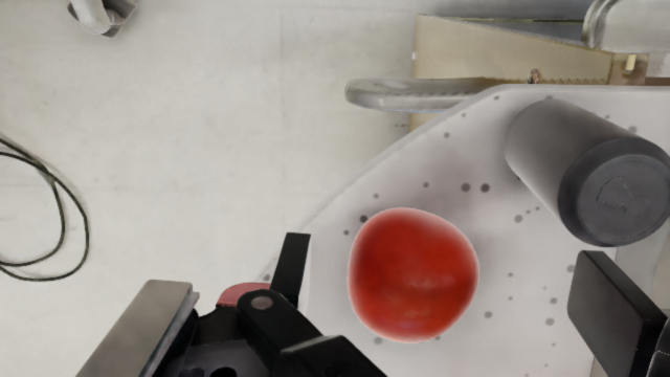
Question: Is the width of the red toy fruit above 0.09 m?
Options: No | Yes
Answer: No

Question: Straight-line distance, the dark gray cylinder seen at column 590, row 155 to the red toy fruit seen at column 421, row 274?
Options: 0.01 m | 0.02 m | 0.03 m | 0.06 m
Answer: 0.06 m

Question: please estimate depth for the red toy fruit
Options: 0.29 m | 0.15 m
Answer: 0.15 m

